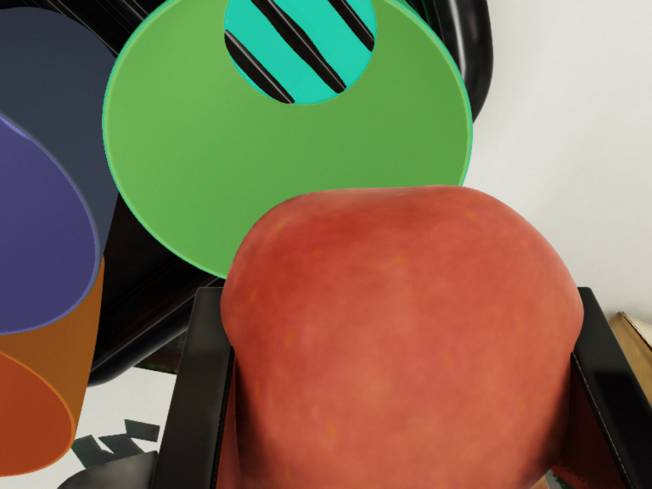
Query: camera to the spot at x=258, y=435 distance pls
Answer in a sentence.
Result: It's roughly 0.070 m from the lens.
Query: Camera-to-spot at x=351, y=473 range? Answer in a sentence.
Result: The depth is 0.065 m.
Query: which is nearer, the spot at x=336, y=381 or the spot at x=108, y=436
Tell me briefly.
Result: The spot at x=336, y=381, it seems.
Query: Calculate the distance from the spot at x=351, y=473 to the spot at x=108, y=436. Tell me briefly.
Result: Roughly 0.310 m.
